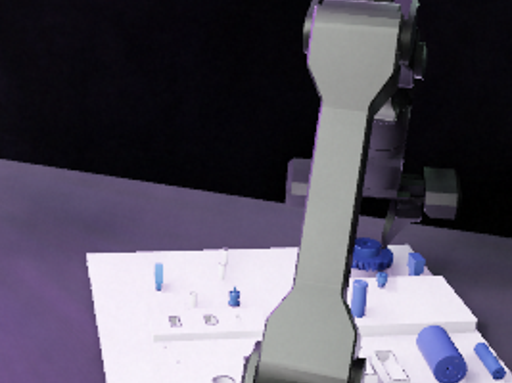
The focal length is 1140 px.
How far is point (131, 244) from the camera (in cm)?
135.3
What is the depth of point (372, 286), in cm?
122.5
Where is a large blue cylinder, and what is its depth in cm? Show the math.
Position in the image: (443, 353)
Opposite edges: (425, 327), (458, 382)
Size in pixels = √((458 − 425)² + (382 − 327)²) = 64 px
True size ≈ 6.4 cm
Depth = focal length × true size / size in pixels = 1140 × 6.4 / 64 = 114.0 cm
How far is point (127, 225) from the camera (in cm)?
140.7
